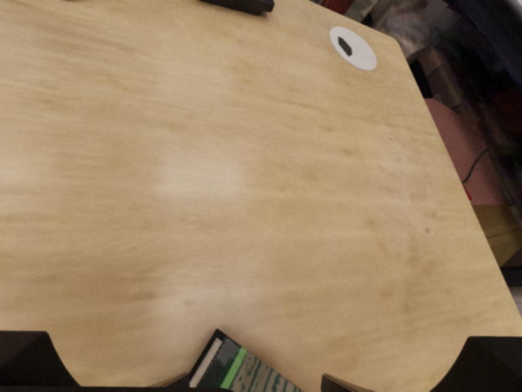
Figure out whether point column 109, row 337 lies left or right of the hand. left
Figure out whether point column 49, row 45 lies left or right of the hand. left
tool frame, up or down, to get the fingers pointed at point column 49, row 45 up
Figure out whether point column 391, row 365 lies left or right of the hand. right
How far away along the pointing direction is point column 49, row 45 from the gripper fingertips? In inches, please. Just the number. 5
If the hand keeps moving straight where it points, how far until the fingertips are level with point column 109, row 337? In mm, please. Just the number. 17
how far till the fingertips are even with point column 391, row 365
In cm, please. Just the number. 6
